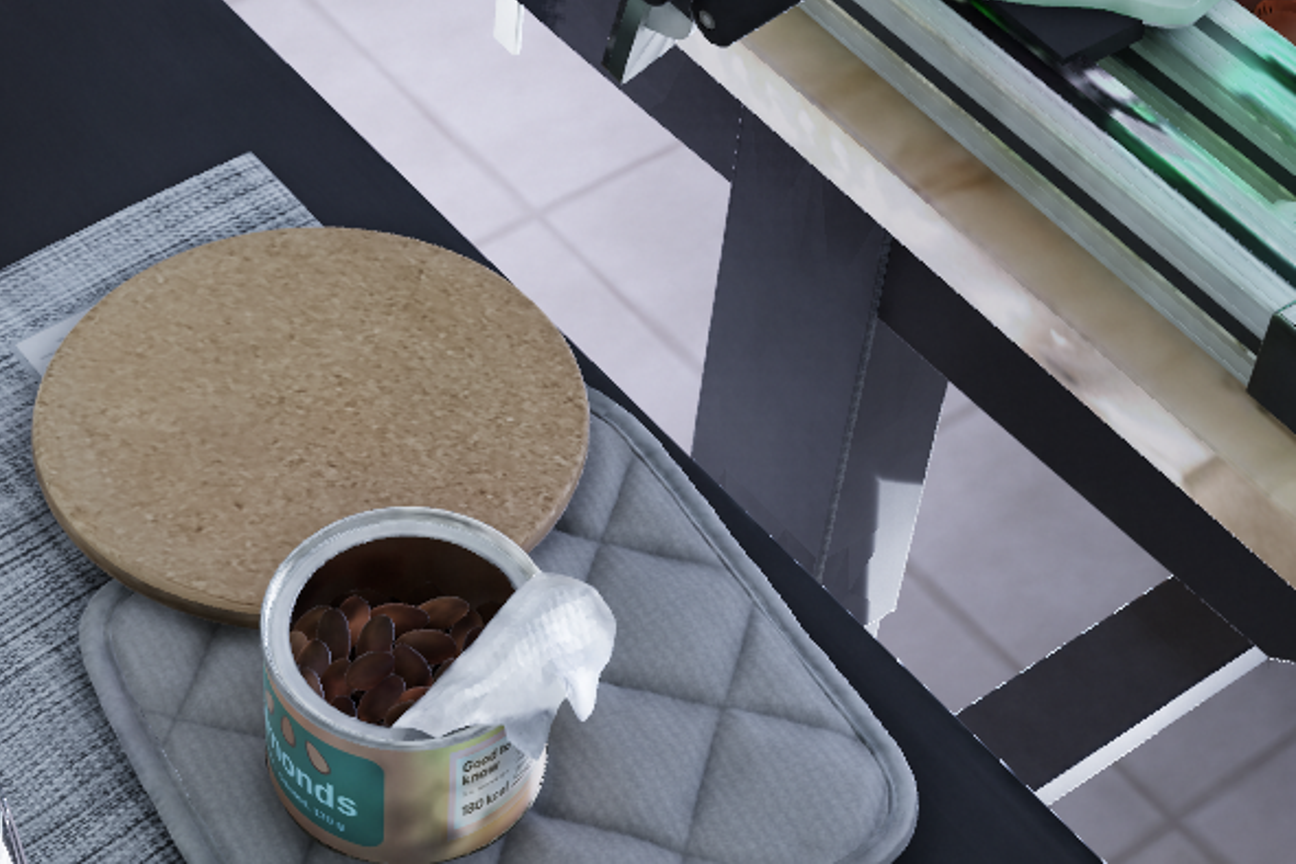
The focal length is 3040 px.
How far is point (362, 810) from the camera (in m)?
0.87
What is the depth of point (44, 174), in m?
1.10
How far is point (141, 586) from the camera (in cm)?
94.9
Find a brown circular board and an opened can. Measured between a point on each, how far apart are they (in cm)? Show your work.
Brown circular board: at (297, 384), depth ≈ 101.4 cm
Opened can: at (369, 799), depth ≈ 86.4 cm
Gap across the image ≈ 11.4 cm
Depth gap = 101.4 - 86.4 = 15.0 cm
Total distance = √(gap across the image² + depth gap²) = √(11.4² + 15.0²) = 18.8 cm
